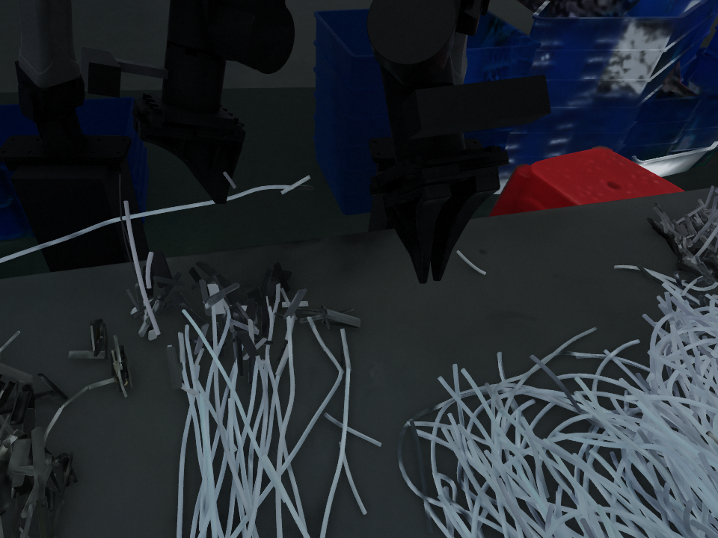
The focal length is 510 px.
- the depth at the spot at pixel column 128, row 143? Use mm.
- 828mm.
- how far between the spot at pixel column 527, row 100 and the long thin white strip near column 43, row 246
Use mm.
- 458mm.
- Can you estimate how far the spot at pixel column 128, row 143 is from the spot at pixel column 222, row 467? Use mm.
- 608mm.
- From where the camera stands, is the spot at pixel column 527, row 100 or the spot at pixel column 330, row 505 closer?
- The spot at pixel column 527, row 100.
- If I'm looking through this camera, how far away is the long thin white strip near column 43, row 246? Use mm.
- 488mm.
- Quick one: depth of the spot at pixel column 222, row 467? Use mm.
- 440mm.
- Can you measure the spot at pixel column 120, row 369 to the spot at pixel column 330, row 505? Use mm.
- 239mm.
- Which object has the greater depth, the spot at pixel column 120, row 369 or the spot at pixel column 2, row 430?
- The spot at pixel column 120, row 369.
